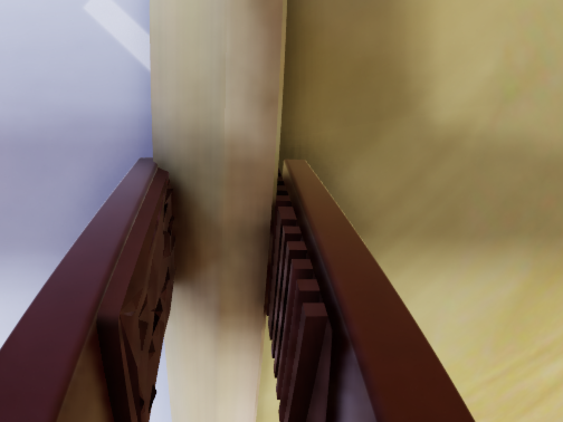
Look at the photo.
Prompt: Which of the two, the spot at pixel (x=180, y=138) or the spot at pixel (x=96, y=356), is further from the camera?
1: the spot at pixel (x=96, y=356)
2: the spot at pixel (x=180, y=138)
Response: 2

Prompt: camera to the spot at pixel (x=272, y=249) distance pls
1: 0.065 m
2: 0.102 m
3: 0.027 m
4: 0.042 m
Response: 1

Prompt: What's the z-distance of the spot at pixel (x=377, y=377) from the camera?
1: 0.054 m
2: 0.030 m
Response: 2

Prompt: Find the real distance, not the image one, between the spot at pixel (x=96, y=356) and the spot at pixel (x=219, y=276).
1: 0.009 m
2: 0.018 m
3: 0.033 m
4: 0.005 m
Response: 3

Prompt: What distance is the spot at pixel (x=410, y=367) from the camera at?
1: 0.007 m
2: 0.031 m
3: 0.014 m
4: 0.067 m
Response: 2

